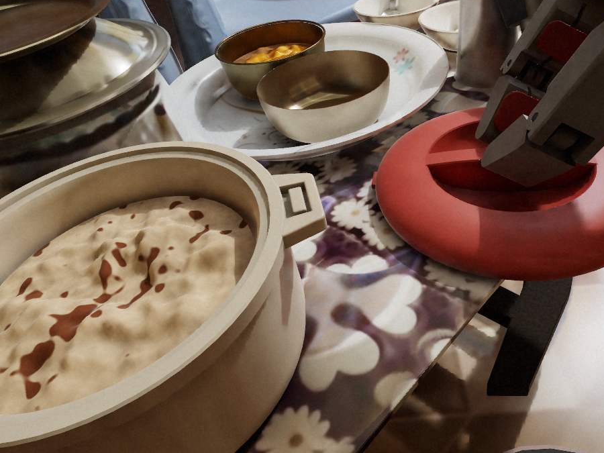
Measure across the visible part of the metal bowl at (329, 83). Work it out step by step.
True size: about 11.3 cm
Edge pixels: (264, 112), (389, 77)
Size in pixels = sqrt((389 - 264)^2 + (112 - 77)^2) = 130 px
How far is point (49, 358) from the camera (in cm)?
20.8
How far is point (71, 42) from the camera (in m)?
0.31
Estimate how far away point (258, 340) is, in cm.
20.4
